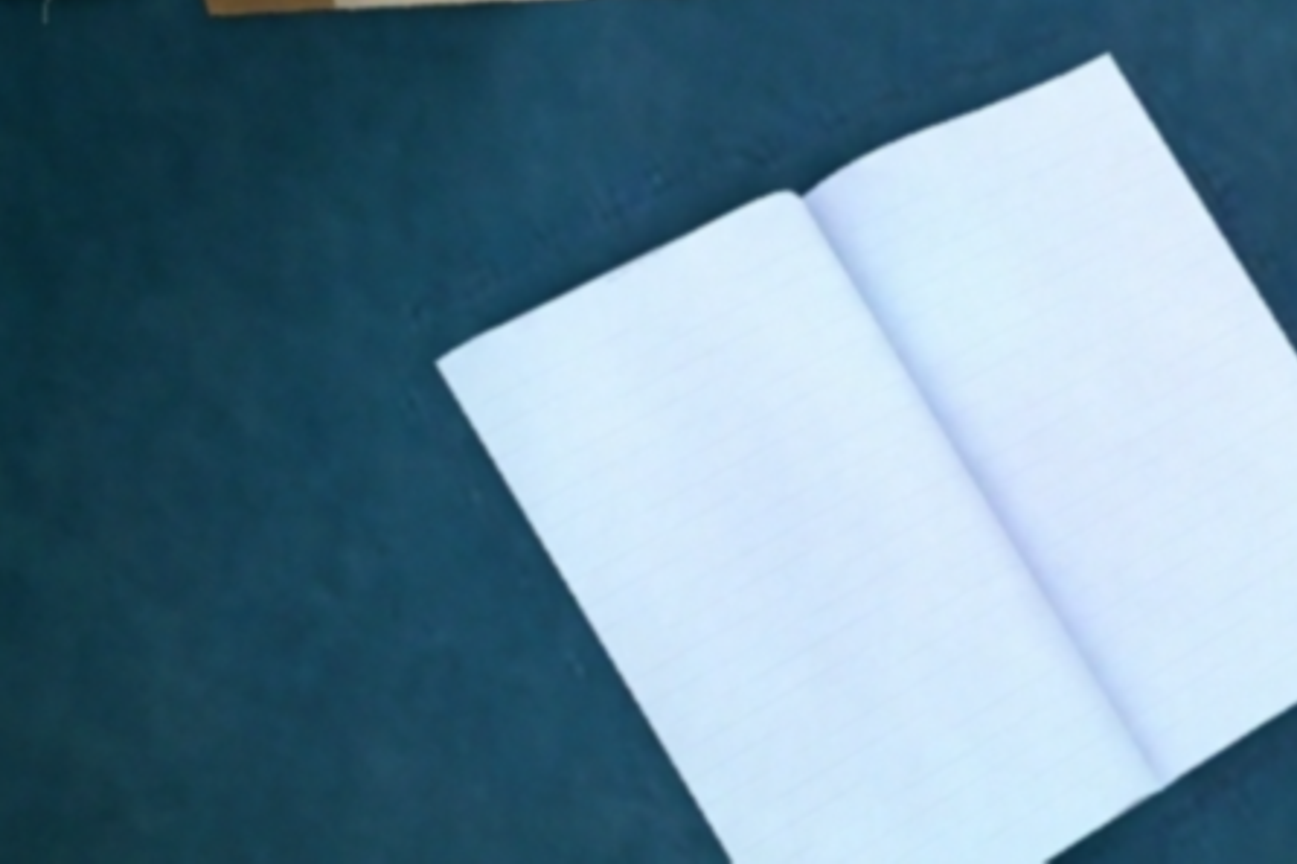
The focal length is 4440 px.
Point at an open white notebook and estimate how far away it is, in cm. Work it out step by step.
Position in the image: (1028, 557)
Edge pixels: (768, 195), (1134, 805)
Apparent size = √((1134 - 768)² + (805 - 195)²) = 711 px
Actual size ≈ 20.8 cm
Depth = focal length · actual size / apparent size = 4440 · 20.8 / 711 = 129.9 cm
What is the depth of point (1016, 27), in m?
1.42
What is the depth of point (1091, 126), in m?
1.41
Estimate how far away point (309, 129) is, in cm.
125.0
